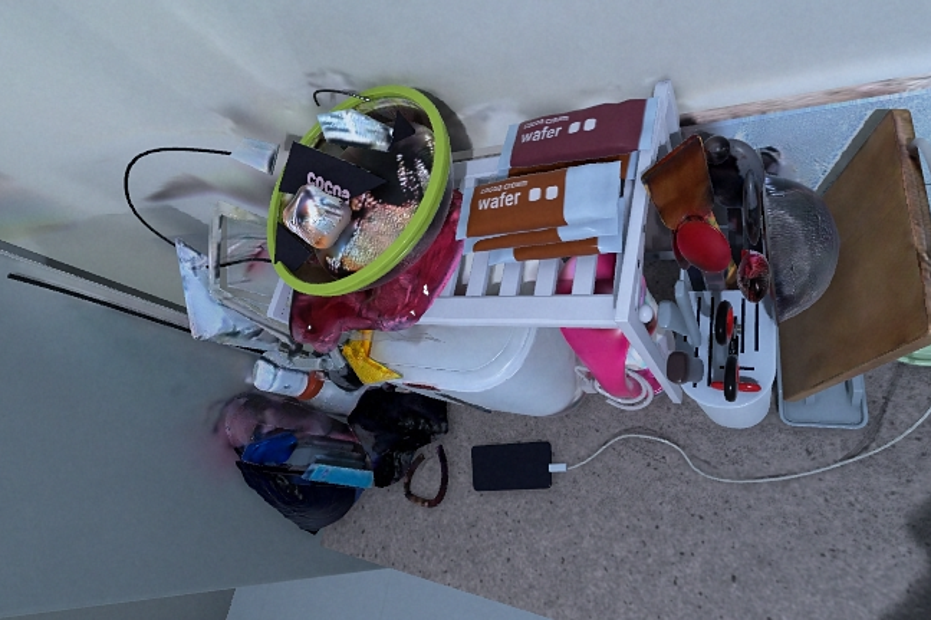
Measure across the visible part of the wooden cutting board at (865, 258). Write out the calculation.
Physical size ≈ 22.8 cm
Edges: (865, 139), (865, 372)
Size in the image = 372 - 139 = 233 px
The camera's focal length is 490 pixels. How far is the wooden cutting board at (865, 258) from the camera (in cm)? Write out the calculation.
Depth = focal length * physical size / size in the image = 490 * 22.8 / 233 = 47.9 cm
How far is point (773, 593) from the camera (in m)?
0.607
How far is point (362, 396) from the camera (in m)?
0.912
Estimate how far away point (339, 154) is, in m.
0.623
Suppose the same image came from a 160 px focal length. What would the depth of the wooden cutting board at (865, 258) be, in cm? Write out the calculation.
Depth = focal length * physical size / size in the image = 160 * 22.8 / 233 = 15.7 cm
